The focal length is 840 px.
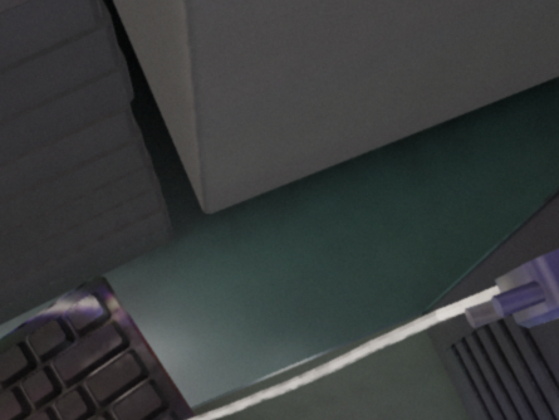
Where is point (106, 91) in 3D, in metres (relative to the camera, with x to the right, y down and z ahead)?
(-0.068, -0.047, 0.322)

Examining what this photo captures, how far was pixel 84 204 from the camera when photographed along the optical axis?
400 millimetres

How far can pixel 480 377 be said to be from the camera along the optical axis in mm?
440

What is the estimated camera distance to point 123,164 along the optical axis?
0.38m

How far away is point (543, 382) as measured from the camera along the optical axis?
36.8 centimetres

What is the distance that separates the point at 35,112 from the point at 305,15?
4.44 inches

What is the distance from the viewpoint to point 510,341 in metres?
0.38

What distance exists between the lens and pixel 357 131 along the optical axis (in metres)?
0.49

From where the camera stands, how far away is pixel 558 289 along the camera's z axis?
0.23 meters

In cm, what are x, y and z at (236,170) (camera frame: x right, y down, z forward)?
(-2.4, -2.2, 46.4)

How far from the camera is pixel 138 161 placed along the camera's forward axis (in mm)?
390
